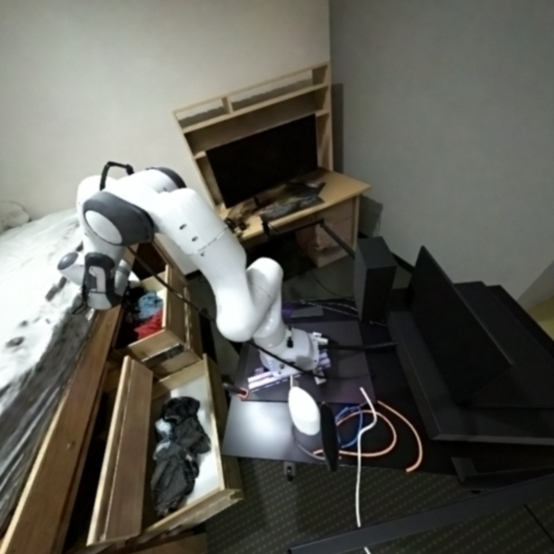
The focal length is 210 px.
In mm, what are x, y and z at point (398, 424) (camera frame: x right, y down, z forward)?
(359, 434, 609)

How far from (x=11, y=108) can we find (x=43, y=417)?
200.2 centimetres

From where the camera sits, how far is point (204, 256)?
41.9 cm

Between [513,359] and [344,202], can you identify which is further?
[344,202]

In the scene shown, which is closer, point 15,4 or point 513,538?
point 513,538

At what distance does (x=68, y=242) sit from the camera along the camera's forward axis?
1.113 m

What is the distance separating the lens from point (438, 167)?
133.1cm

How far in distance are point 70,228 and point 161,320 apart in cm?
76.9

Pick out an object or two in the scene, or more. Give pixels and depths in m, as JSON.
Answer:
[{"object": "dark grey clothing", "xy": [175, 481], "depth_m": 0.879}, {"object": "drawer", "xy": [119, 481], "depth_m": 0.701}, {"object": "screen", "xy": [285, 160], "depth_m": 1.697}]

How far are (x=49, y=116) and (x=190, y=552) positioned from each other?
8.773ft

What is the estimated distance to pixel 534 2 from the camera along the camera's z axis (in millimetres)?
786

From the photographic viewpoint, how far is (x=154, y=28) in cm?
135.9

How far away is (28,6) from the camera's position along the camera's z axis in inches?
45.54

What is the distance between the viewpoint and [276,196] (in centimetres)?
190.8

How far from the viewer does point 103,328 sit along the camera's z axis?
95.2cm

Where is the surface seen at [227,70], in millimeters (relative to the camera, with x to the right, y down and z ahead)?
(-390, -1608, 1601)

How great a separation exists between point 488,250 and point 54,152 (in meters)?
3.061
